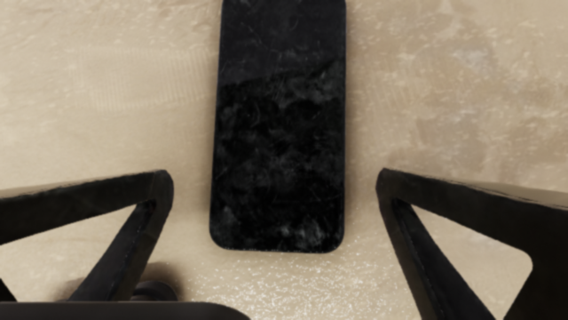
Point (78, 33) is positioned to the gripper's left.
To line up with point (62, 248), the gripper must shift left.
The photo places the black phone at (293, 49) at a depth of 13 cm.
